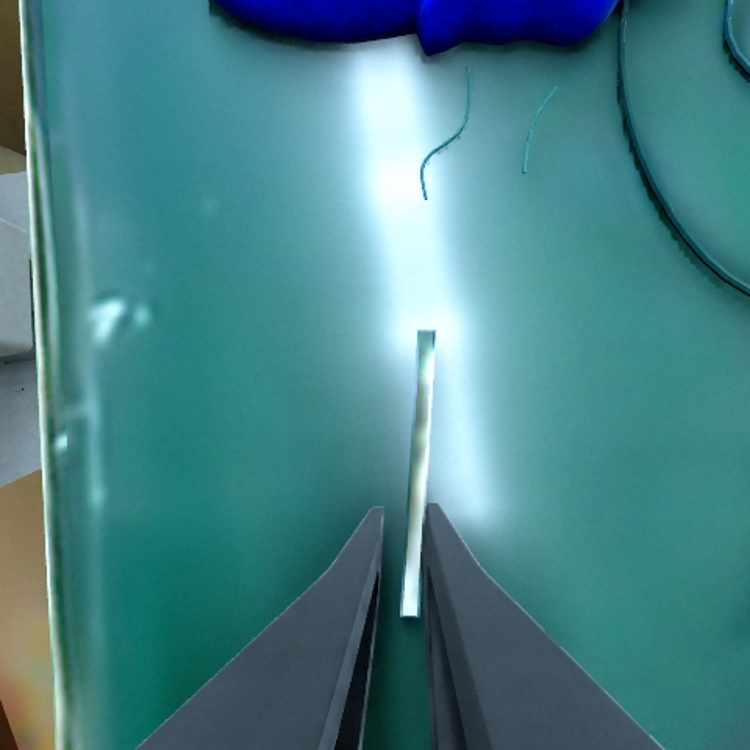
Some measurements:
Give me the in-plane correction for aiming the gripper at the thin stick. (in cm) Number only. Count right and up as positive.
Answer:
[0.3, 1.4]
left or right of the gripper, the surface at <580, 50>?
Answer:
right
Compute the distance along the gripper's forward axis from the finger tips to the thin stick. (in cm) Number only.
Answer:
0.7
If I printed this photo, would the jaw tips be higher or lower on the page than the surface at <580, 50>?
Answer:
lower
